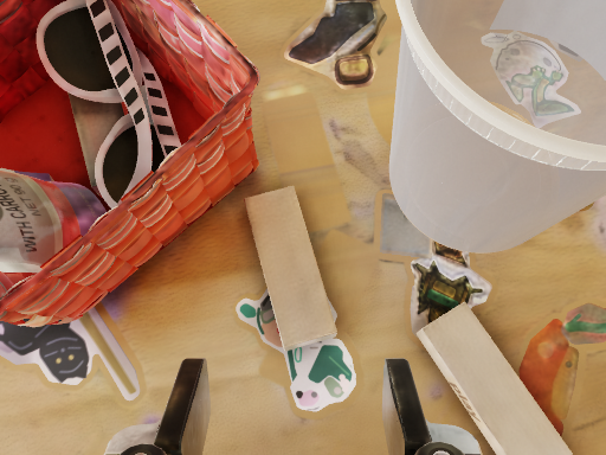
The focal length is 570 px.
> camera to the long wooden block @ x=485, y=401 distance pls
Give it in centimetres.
The distance between the lens and the long wooden block @ x=485, y=401 is 24.4 cm.
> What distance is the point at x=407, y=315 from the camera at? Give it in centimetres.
The distance between the lens and the point at x=407, y=315 is 27.1 cm.
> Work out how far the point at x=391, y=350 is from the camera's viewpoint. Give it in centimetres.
The range from the camera to the point at x=391, y=350 is 26.6 cm.
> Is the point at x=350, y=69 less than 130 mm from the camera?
No
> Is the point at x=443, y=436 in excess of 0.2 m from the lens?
No
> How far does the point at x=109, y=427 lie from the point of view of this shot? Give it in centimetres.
The depth of the point at x=109, y=427 is 25.6 cm.
